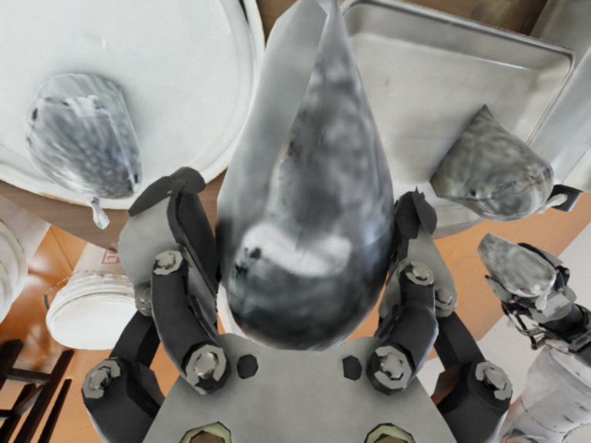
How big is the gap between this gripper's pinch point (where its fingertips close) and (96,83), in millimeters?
237

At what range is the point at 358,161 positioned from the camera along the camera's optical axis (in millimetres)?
77

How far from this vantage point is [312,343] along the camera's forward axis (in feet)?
0.30

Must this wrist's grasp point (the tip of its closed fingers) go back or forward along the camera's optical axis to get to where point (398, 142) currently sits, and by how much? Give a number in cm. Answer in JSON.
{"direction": "forward", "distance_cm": 16.1}

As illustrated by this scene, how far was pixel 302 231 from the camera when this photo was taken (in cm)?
7.6

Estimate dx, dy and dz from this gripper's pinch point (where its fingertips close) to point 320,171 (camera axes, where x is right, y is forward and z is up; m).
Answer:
(0.004, -0.058, 0.001)

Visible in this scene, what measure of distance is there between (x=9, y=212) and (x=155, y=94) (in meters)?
0.29

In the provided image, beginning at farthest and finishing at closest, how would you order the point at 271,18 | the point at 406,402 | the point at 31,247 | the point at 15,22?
1. the point at 31,247
2. the point at 271,18
3. the point at 15,22
4. the point at 406,402

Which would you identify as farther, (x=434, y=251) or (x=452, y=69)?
(x=452, y=69)

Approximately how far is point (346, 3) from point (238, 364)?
22.9 centimetres

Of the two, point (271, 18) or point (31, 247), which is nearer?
point (271, 18)

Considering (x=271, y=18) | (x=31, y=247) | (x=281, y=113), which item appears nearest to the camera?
(x=281, y=113)

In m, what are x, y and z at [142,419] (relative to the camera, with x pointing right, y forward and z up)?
(-0.037, 0.062, -0.047)

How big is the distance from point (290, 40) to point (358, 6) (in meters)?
0.16

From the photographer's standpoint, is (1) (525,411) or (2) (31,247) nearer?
(2) (31,247)

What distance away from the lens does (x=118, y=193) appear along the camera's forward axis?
25.1 cm

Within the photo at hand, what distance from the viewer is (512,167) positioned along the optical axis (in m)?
0.26

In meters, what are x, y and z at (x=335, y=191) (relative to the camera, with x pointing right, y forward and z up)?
(0.012, 0.075, 0.009)

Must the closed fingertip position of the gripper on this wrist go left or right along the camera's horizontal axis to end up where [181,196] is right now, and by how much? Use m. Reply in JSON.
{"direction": "left", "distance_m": 0.042}

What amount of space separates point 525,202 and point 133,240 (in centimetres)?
33.0

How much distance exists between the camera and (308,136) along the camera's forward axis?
72mm

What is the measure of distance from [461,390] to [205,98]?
1.067 ft

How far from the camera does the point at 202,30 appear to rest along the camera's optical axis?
0.841 ft

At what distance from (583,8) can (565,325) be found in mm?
455

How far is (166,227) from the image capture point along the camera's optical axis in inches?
3.23

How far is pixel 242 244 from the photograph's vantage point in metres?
0.08

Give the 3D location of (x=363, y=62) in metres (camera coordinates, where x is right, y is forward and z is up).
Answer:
(0.060, 0.228, 0.141)
